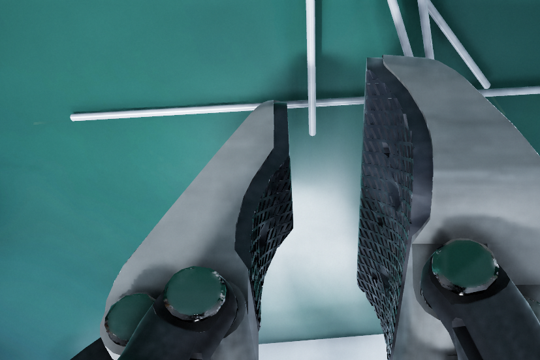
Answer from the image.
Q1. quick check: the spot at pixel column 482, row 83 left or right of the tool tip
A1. right

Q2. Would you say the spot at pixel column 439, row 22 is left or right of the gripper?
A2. right

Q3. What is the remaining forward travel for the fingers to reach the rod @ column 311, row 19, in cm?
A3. approx. 0.7 cm

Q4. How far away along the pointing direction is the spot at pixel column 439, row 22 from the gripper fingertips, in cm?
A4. approx. 1.0 cm

